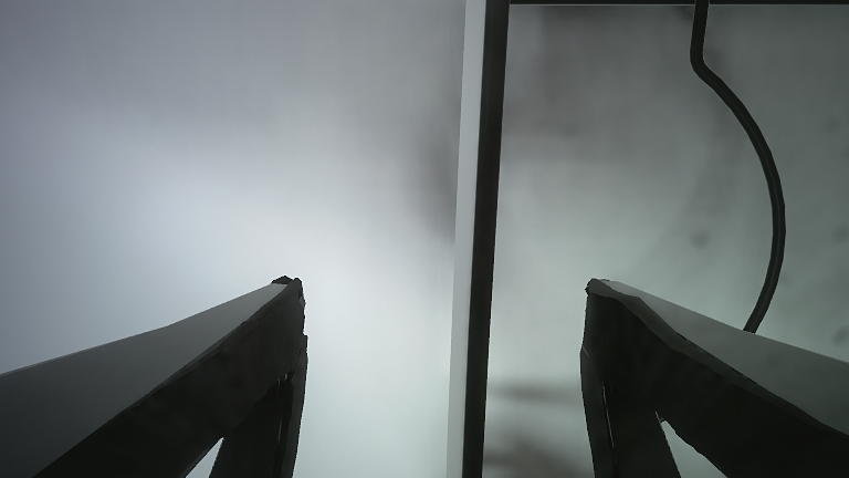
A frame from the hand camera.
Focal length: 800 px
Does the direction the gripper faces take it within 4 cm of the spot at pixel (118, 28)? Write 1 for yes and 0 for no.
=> 0
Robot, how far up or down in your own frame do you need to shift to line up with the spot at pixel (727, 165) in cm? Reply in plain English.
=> Approximately 0.6 cm up.
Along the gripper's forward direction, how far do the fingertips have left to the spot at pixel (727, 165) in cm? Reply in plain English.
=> Something like 4.8 cm.
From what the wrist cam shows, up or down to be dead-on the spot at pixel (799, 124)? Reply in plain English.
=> Nudge it up.
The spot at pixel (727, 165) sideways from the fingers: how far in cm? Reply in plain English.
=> Roughly 5.6 cm to the right for the spot at pixel (727, 165).
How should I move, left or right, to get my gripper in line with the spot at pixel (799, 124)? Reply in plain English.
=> Right!
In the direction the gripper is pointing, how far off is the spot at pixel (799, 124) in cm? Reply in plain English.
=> About 4.9 cm.
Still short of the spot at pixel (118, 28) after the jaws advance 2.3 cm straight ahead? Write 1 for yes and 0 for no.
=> 1
